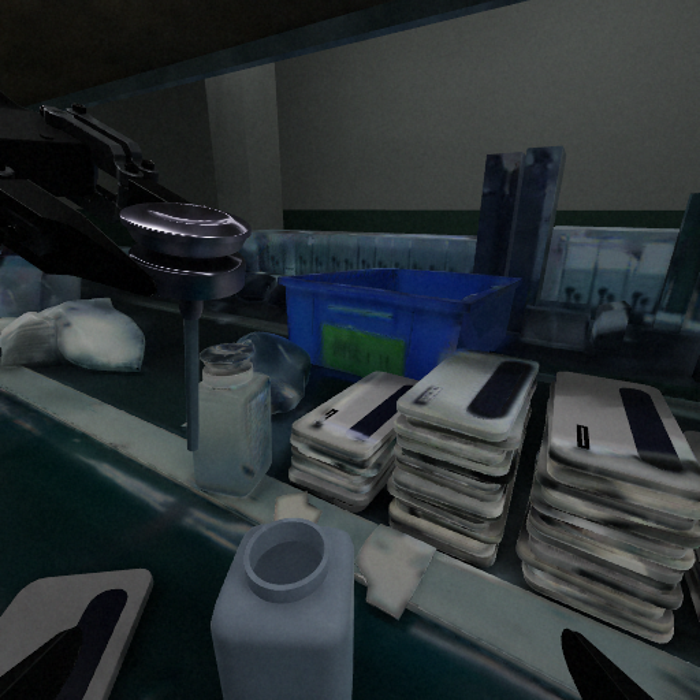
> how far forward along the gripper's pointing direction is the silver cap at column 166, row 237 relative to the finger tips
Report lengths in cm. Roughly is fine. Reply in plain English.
The silver cap at column 166, row 237 is 6 cm ahead.
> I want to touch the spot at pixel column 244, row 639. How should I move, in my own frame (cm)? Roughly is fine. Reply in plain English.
Go 3 cm left, 6 cm down and 5 cm forward.
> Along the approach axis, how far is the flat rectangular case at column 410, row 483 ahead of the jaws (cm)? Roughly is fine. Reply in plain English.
19 cm forward.
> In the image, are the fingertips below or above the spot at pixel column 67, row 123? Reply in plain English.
The fingertips appear below the spot at pixel column 67, row 123 in the image.
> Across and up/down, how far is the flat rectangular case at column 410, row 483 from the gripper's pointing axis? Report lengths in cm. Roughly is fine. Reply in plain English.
In the tool frame, pointing the fingers straight at the flat rectangular case at column 410, row 483 calls for a shift of 5 cm right and 8 cm down.
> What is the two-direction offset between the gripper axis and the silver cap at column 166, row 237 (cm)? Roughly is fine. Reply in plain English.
Move 5 cm left and 8 cm up to align with the silver cap at column 166, row 237.
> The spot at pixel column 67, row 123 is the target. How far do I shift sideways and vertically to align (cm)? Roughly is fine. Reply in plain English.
Approximately 12 cm left and 13 cm up.
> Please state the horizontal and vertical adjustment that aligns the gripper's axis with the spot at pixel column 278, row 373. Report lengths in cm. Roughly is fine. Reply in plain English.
The alignment correction needed for the spot at pixel column 278, row 373 in the gripper frame is 8 cm left and 5 cm down.
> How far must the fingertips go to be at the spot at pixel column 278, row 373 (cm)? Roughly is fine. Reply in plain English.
The fingertips are 38 cm from the spot at pixel column 278, row 373.
